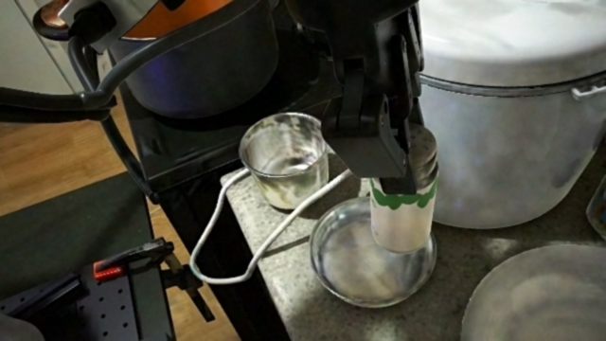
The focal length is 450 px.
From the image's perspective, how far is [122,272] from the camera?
24.03 inches

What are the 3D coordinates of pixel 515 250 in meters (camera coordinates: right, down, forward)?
(0.225, 0.085, 0.478)

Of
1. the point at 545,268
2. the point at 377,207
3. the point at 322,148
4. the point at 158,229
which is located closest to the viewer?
the point at 377,207

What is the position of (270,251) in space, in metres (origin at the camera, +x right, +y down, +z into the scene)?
(-0.038, 0.093, 0.518)

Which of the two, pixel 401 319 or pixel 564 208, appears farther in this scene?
pixel 564 208

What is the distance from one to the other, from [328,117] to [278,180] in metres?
0.30

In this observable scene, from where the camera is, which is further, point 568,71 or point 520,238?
point 520,238

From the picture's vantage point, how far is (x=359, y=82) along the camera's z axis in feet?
0.67

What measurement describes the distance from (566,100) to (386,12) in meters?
0.23

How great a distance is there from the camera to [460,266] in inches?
18.66

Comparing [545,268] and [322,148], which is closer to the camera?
[545,268]

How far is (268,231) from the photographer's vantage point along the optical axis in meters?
0.54

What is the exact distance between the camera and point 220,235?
69.7cm

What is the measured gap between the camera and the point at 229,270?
0.77 meters

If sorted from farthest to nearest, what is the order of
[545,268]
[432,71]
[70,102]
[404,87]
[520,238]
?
[520,238] → [545,268] → [432,71] → [404,87] → [70,102]

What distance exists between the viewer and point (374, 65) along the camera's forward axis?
0.20 meters

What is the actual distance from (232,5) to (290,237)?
1.350 feet

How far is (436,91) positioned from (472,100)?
28 mm

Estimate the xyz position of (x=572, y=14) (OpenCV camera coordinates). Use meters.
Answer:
(0.193, -0.111, 0.322)

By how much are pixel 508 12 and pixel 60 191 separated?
2020 millimetres

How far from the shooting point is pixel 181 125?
0.63 metres

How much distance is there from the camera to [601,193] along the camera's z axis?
1.480 feet

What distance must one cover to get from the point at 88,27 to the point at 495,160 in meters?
0.34
